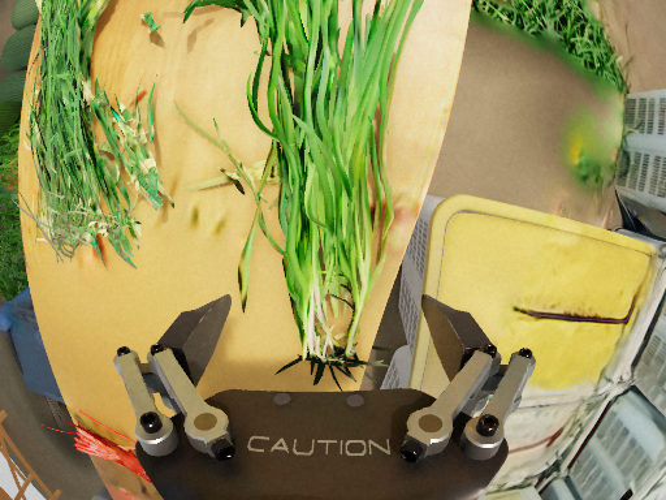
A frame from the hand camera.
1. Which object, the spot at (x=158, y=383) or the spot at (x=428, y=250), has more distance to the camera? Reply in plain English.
The more distant is the spot at (x=428, y=250).
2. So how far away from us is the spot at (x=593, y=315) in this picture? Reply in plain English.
About 0.560m.
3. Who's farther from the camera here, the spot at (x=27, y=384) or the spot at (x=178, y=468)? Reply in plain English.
The spot at (x=27, y=384) is farther.
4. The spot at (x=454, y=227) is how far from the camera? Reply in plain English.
About 0.522m.
